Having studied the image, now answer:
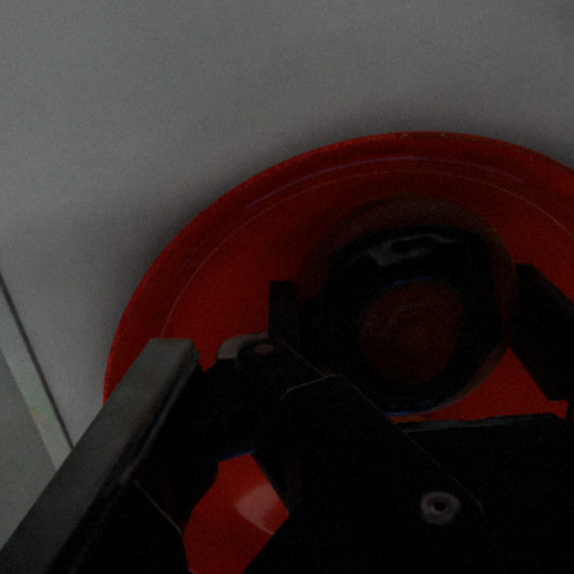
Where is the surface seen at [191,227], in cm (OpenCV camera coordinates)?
(-2.5, -1.5, 15.9)

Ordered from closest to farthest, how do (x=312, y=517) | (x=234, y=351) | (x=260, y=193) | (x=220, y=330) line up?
(x=312, y=517) → (x=234, y=351) → (x=260, y=193) → (x=220, y=330)

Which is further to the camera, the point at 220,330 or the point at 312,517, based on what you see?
the point at 220,330

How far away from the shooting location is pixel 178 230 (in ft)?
0.595

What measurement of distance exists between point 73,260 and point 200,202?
0.044m

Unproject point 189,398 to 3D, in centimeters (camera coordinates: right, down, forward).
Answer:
(-1.9, 2.2, 11.1)

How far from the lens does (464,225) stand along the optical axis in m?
0.140

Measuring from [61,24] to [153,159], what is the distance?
0.128ft

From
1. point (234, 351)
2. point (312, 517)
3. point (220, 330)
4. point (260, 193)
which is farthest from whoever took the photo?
point (220, 330)

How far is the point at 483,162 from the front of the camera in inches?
6.64

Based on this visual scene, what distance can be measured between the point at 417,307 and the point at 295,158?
0.048 meters

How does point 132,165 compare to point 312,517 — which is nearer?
point 312,517

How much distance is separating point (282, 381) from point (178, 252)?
73 mm

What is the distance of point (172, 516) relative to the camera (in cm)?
10.4

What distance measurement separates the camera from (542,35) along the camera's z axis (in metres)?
0.164

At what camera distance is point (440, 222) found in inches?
5.49

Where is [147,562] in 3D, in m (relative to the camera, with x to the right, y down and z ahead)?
(-0.018, 0.035, 0.072)

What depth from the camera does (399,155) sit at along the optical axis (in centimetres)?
16.8

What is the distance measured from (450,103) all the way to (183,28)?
74 mm

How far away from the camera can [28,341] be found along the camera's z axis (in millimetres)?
194

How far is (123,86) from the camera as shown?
166 millimetres

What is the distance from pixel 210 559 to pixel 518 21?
20.0cm
